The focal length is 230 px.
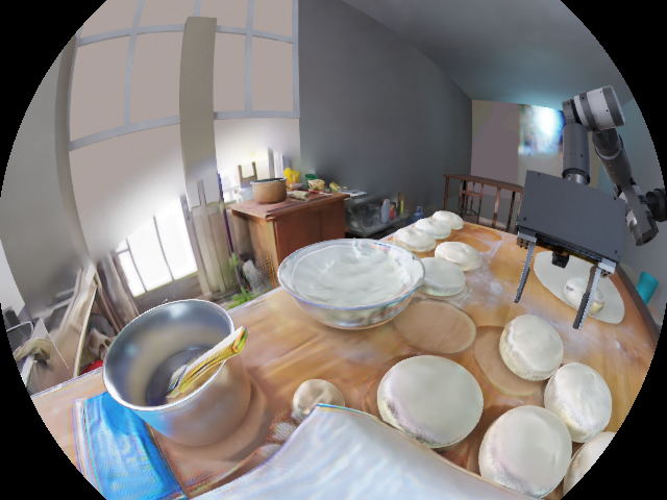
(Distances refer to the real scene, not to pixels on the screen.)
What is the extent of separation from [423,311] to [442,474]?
0.23 metres

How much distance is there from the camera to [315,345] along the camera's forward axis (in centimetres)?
26.4

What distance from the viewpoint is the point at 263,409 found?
0.589 feet

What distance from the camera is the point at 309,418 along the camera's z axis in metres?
0.14

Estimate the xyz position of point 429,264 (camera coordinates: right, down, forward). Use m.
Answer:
(0.164, 0.024, 0.373)

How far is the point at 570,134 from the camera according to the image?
0.17 metres

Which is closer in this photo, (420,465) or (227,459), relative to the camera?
(420,465)

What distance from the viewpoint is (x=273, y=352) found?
9.91 inches

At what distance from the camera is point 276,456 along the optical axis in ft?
0.38

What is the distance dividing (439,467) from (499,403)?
111mm

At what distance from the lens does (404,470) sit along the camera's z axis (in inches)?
3.92

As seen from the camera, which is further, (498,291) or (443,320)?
(498,291)

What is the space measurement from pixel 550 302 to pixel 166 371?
0.58 metres

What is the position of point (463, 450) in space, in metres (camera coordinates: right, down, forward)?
(0.111, 0.172, 0.124)

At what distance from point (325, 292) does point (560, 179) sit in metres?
0.36

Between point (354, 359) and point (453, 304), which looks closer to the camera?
point (354, 359)

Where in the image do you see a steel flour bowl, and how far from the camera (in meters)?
(384, 277), 0.347 meters

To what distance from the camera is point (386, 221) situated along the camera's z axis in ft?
6.80
